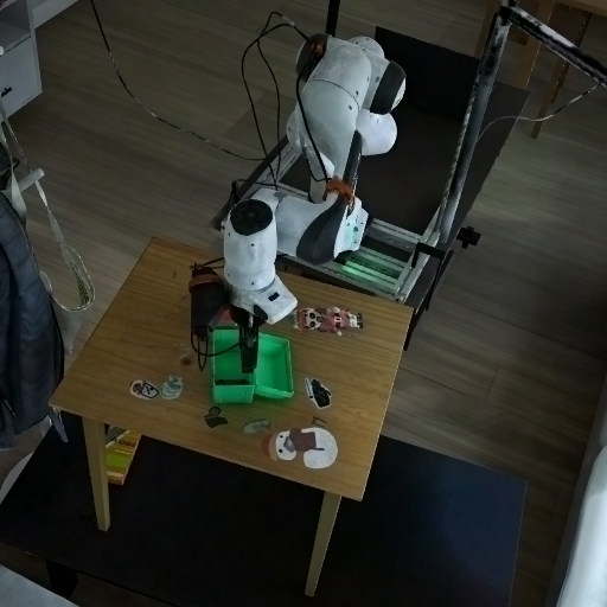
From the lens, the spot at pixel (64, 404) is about 1.59 m away.
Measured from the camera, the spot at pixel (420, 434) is 2.79 m away.
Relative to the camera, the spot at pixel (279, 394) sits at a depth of 1.62 m.
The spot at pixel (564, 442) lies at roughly 2.83 m from the camera.
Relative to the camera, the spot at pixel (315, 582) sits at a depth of 1.88 m.
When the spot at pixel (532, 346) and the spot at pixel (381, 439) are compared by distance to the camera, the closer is the spot at pixel (381, 439).
